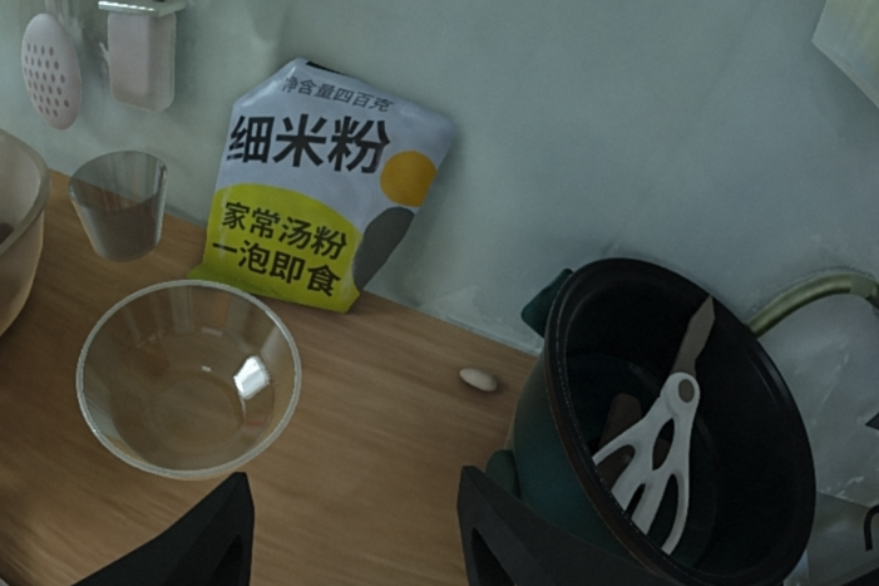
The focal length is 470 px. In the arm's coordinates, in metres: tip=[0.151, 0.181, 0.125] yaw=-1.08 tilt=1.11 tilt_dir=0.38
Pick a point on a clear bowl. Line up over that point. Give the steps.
Clear bowl: pixel (167, 399)
Spot straight below the gripper: (295, 577)
Error right in the image ≈ -0.085 m
Error up in the image ≈ 0.102 m
Image right, in the arm's axes = (cos(yaw), sin(yaw)) = (cos(-1.08), sin(-1.08)) = (0.471, -0.882)
Image up, in the arm's axes = (-sin(yaw), cos(yaw)) = (0.882, 0.471)
Move = error right * image right + error up * image up = -0.085 * (0.471, -0.882) + 0.102 * (0.882, 0.471) = (0.050, 0.123) m
New position = tip + move = (0.151, 0.181) + (0.050, 0.123) = (0.201, 0.304) m
Distance to move = sqrt(0.050^2 + 0.123^2) = 0.133 m
Lined up to begin with (within 0.02 m)? 0.133 >= 0.02, so no
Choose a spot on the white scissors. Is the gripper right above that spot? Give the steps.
White scissors: pixel (684, 377)
Spot straight below the gripper: (295, 577)
Error right in the image ≈ 0.220 m
Error up in the image ≈ 0.080 m
Image right, in the arm's axes = (cos(yaw), sin(yaw)) = (cos(-1.08), sin(-1.08)) = (0.471, -0.882)
Image up, in the arm's axes = (-sin(yaw), cos(yaw)) = (0.882, 0.471)
Move = error right * image right + error up * image up = 0.220 * (0.471, -0.882) + 0.080 * (0.882, 0.471) = (0.174, -0.156) m
New position = tip + move = (0.151, 0.181) + (0.174, -0.156) = (0.325, 0.025) m
Distance to move = sqrt(0.174^2 + (-0.156)^2) = 0.234 m
Lined up (within 0.02 m)? 0.234 >= 0.02, so no
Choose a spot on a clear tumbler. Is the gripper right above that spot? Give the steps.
Clear tumbler: pixel (118, 213)
Spot straight below the gripper: (295, 577)
Error right in the image ≈ -0.144 m
Error up in the image ≈ 0.211 m
Image right, in the arm's axes = (cos(yaw), sin(yaw)) = (cos(-1.08), sin(-1.08)) = (0.471, -0.882)
Image up, in the arm's axes = (-sin(yaw), cos(yaw)) = (0.882, 0.471)
Move = error right * image right + error up * image up = -0.144 * (0.471, -0.882) + 0.211 * (0.882, 0.471) = (0.118, 0.226) m
New position = tip + move = (0.151, 0.181) + (0.118, 0.226) = (0.269, 0.407) m
Distance to move = sqrt(0.118^2 + 0.226^2) = 0.255 m
Lined up (within 0.02 m)? 0.255 >= 0.02, so no
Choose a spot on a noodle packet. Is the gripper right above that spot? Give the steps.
Noodle packet: pixel (351, 180)
Spot straight below the gripper: (295, 577)
Error right in the image ≈ 0.014 m
Error up in the image ≈ 0.207 m
Image right, in the arm's axes = (cos(yaw), sin(yaw)) = (cos(-1.08), sin(-1.08)) = (0.471, -0.882)
Image up, in the arm's axes = (-sin(yaw), cos(yaw)) = (0.882, 0.471)
Move = error right * image right + error up * image up = 0.014 * (0.471, -0.882) + 0.207 * (0.882, 0.471) = (0.189, 0.085) m
New position = tip + move = (0.151, 0.181) + (0.189, 0.085) = (0.340, 0.266) m
Distance to move = sqrt(0.189^2 + 0.085^2) = 0.207 m
Lined up (within 0.02 m)? 0.207 >= 0.02, so no
